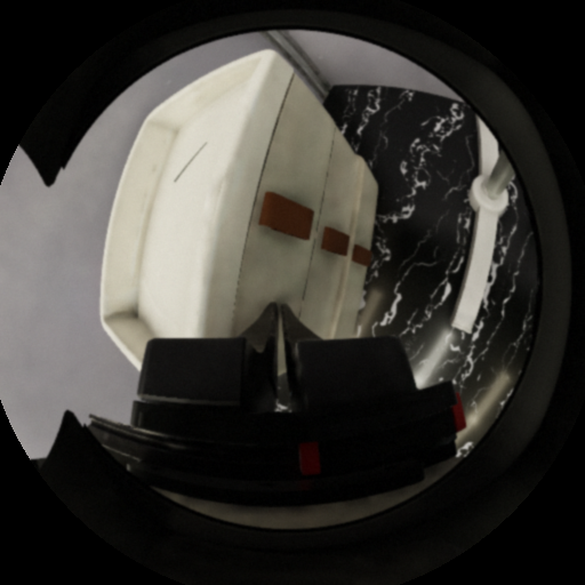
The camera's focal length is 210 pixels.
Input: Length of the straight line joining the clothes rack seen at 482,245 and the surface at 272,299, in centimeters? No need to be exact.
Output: About 26 cm
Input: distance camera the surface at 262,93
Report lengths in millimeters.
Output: About 91 mm
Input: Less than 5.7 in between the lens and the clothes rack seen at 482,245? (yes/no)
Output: No
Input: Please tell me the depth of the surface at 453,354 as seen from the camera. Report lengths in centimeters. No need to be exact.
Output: About 23 cm
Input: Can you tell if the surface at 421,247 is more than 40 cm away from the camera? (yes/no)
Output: No
